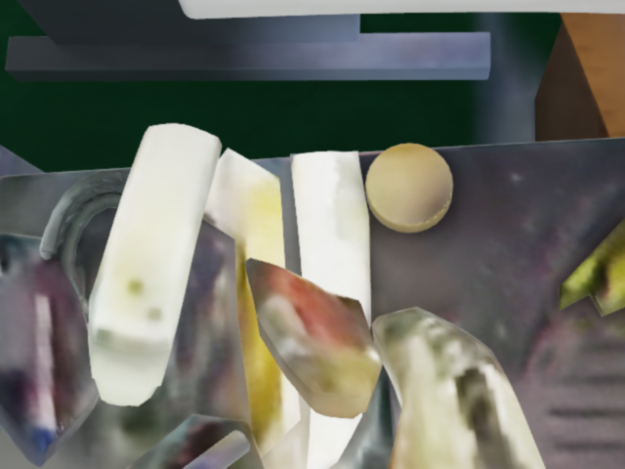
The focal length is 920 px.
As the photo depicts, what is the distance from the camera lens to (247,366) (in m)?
0.633

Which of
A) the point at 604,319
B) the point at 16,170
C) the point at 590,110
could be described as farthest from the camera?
the point at 590,110

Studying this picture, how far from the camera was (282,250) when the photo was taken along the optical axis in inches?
25.54

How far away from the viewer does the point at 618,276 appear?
611 mm

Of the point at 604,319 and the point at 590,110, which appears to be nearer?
the point at 604,319

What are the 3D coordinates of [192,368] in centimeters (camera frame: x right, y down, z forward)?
(-8.2, 9.3, 63.7)

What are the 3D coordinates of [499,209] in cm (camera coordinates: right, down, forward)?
(13.0, -1.7, 64.1)

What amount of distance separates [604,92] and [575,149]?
236 millimetres

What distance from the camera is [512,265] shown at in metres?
0.631

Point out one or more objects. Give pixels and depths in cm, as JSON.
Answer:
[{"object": "dark grey cable coil", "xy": [104, 193], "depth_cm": 65.5}, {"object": "beige tape roll", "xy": [395, 193], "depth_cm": 63.0}]

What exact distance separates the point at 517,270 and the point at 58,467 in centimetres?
34.1

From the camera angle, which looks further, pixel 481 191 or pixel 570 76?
pixel 570 76

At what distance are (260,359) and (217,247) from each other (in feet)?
0.280

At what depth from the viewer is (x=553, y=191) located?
63.9cm

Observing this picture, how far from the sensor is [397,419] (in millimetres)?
604

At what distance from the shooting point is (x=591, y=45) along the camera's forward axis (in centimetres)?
86.7

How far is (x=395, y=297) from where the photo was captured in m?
0.634

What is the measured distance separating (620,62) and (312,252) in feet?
1.326
